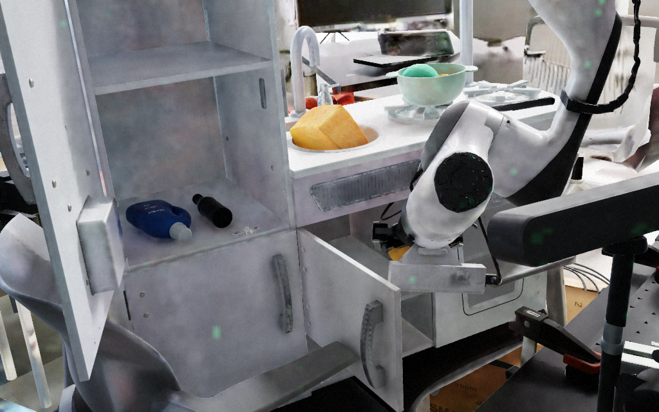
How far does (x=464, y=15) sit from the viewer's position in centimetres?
137.0

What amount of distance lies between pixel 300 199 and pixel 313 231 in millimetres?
375

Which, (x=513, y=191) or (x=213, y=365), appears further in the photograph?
(x=213, y=365)

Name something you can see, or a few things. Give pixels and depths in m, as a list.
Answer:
- tap spout (316,61): 1.273 m
- green bowl (413,87): 1.169 m
- tap knob (324,91): 1.239 m
- open door (372,306): 0.878 m

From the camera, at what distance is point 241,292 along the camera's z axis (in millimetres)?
1022

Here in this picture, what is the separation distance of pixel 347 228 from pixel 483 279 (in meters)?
0.499

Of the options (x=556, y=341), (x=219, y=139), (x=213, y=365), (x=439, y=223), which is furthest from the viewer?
(x=219, y=139)

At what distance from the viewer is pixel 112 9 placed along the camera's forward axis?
1102 millimetres

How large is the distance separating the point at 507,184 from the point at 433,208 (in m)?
0.113

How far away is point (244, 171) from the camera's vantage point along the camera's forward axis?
3.838 feet

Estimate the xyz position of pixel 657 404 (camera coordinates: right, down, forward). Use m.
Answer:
(0.198, 0.120, 0.424)

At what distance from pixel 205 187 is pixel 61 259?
57.4 cm

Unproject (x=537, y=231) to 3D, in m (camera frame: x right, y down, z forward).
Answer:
(0.118, 0.014, 0.398)

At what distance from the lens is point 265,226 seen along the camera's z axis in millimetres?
1041

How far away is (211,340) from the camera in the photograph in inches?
40.27

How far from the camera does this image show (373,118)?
48.98 inches

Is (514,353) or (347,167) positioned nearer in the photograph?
(347,167)

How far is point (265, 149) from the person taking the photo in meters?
1.057
